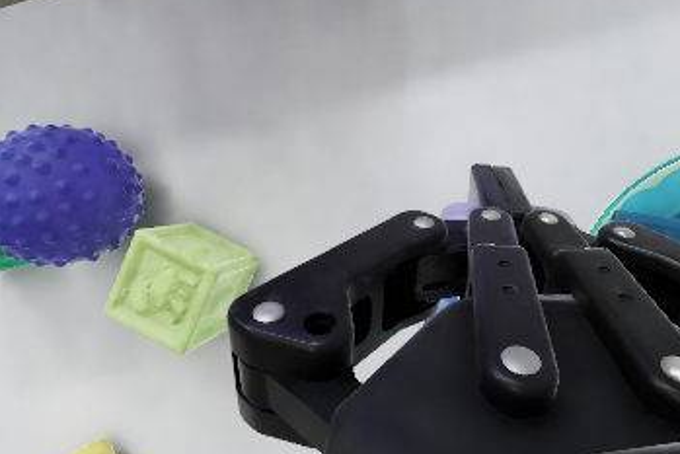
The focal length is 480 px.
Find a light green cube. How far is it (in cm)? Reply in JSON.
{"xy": [154, 281], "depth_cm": 27.1}
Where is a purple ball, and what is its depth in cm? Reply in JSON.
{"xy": [51, 170], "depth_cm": 25.3}
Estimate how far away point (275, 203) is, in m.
0.313
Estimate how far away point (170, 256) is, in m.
0.268
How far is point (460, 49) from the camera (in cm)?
29.2
